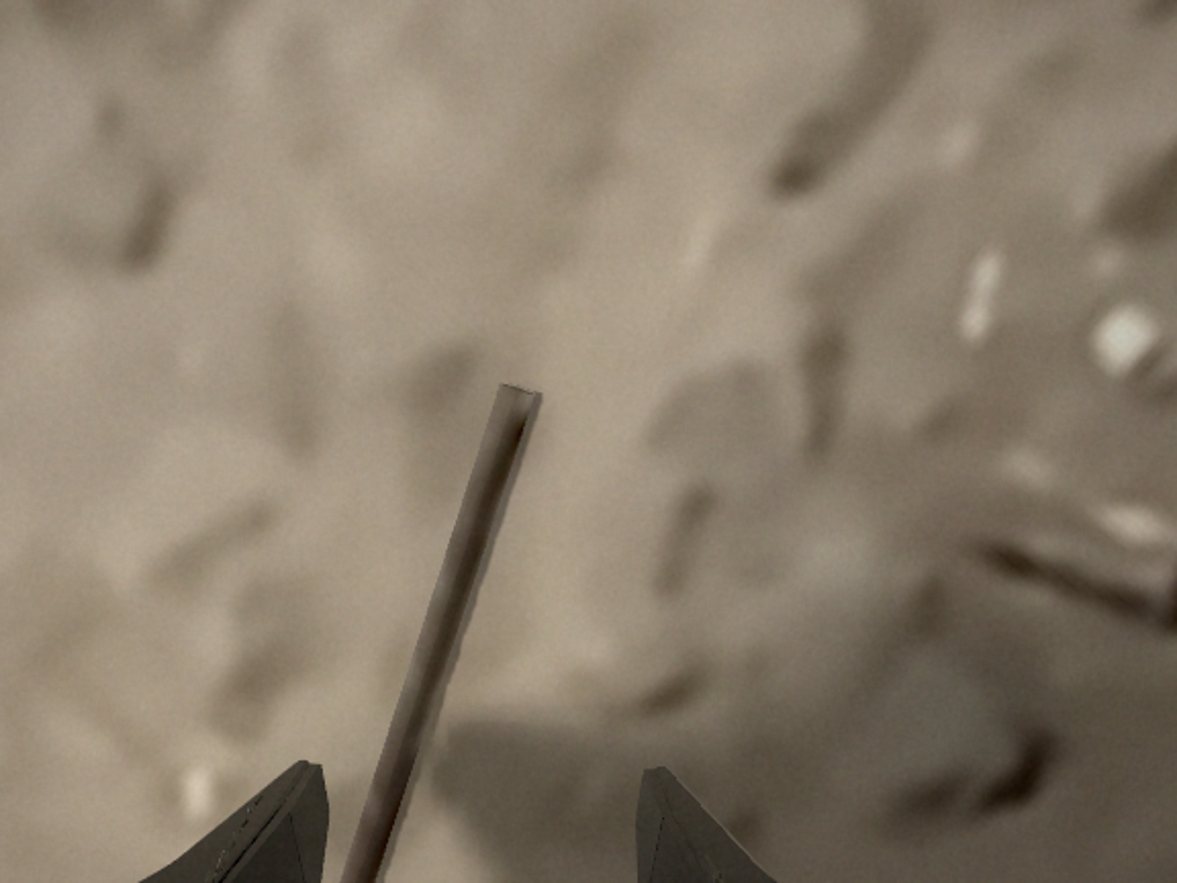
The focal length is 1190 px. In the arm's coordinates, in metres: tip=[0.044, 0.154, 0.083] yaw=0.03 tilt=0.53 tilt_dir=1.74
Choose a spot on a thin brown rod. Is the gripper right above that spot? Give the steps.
Thin brown rod: at (370, 857)
Going straight down, the gripper lands at: (502, 675)
Gap right in the image ≈ -0.018 m
Gap up in the image ≈ -0.026 m
Image right, in the arm's axes = (cos(yaw), sin(yaw)) = (cos(0.03), sin(0.03)) = (1.000, 0.030)
Image up, in the arm's axes = (-sin(yaw), cos(yaw)) = (-0.030, 1.000)
Move = gap right × image right + gap up × image up = -0.018 × (1.000, 0.030) + (-0.026) × (-0.030, 1.000) = (-0.017, -0.027) m
Target = tip + move = (0.044, 0.154) + (-0.017, -0.027) = (0.027, 0.127) m
Distance to move = √((-0.017)² + (-0.027)²) = 0.032 m
Lined up (within 0.02 m)? 0.032 ≥ 0.02, so no
